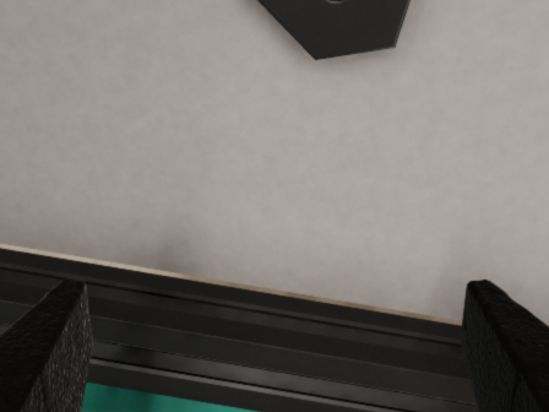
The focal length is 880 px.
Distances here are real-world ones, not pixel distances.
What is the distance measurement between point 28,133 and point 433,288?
3.85 inches

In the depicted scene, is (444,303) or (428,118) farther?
(444,303)

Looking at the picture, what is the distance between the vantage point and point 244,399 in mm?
198

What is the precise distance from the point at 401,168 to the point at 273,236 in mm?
33

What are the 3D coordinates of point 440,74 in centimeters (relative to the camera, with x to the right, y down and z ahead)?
(3.4, -2.7, 17.8)

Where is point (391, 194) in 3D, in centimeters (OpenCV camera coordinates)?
(2.6, -0.3, 19.2)

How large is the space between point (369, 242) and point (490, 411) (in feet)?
0.253

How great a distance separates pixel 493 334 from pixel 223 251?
0.303 ft

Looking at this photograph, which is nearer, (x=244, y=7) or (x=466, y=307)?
(x=466, y=307)

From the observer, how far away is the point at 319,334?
0.668 feet

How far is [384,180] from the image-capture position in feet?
0.626

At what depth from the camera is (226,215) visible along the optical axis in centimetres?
19.8

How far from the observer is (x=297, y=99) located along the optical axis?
0.601 ft

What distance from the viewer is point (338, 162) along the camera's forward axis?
7.46 inches

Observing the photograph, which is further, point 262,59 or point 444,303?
point 444,303

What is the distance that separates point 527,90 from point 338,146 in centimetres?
4.0

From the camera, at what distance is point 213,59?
18.0 centimetres

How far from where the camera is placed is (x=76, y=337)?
12.8cm

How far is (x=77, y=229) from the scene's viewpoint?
0.204 m

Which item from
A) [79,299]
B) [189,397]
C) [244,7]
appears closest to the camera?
[79,299]

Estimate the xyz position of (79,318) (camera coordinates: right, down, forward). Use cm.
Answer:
(-2.9, 1.7, 12.9)

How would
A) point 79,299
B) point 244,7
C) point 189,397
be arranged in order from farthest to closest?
point 189,397 → point 244,7 → point 79,299

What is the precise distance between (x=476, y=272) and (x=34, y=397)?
0.119 meters
